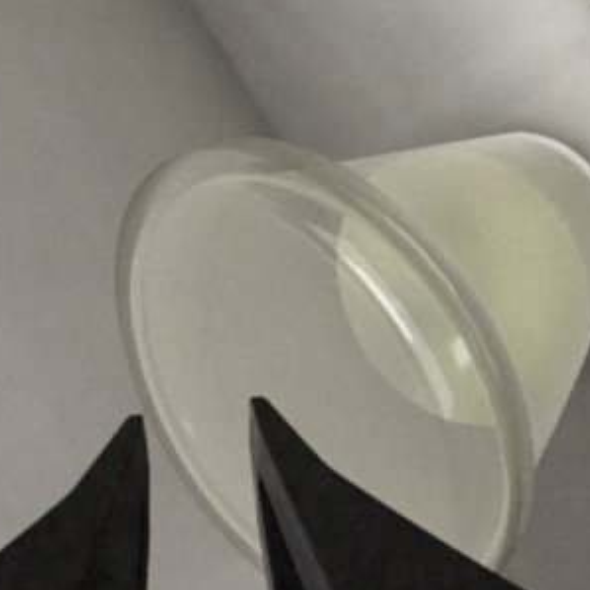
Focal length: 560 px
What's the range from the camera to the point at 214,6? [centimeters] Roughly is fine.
28 cm

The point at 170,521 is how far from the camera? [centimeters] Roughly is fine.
23 cm

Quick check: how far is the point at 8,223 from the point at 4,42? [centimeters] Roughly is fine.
11 cm

